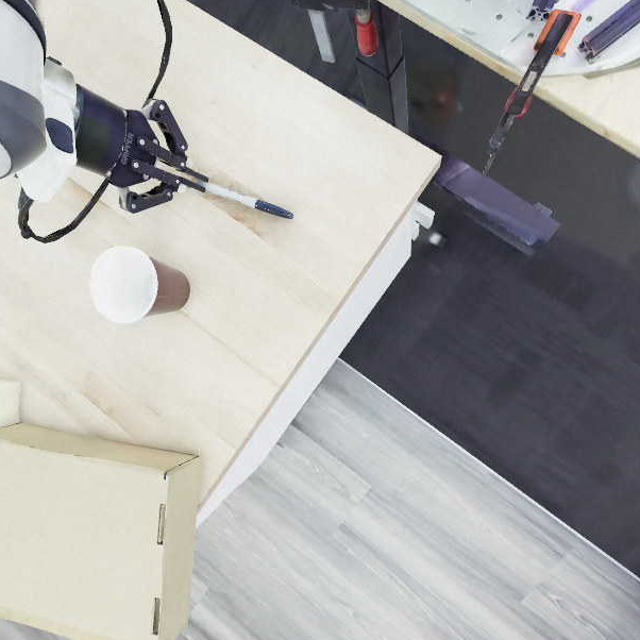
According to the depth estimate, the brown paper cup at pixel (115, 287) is 55.7 centimeters from the camera.
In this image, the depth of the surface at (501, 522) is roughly 135.8 centimeters.
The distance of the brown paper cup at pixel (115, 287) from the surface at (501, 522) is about 130.8 centimeters.
